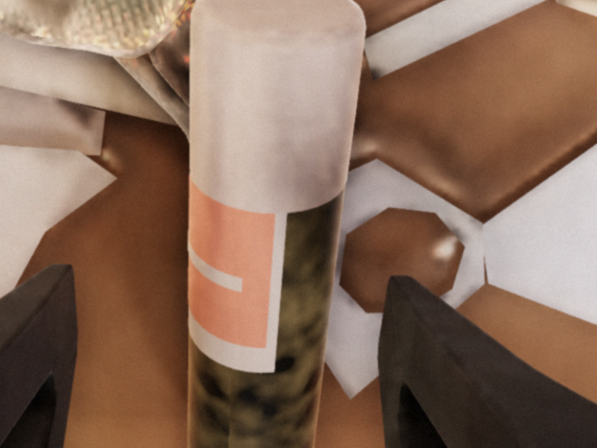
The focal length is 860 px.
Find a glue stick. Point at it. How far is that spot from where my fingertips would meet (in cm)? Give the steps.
Where the fingertips would meet: at (230, 307), depth: about 11.6 cm
Glue stick: at (241, 248), depth: about 9.5 cm
Ahead = object depth - fingertip depth = 9.5 - 11.6 = -2.1 cm
Right of the fingertips: about 0.2 cm
Down from the fingertips: about -1.0 cm
Total distance = sqrt(ahead^2 + right^2 + down^2) = sqrt((-2.1)^2 + 0.2^2 + (-1.0)^2) = 2.3 cm
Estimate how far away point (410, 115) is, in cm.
12.1
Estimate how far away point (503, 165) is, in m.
0.12
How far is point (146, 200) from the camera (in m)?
0.12
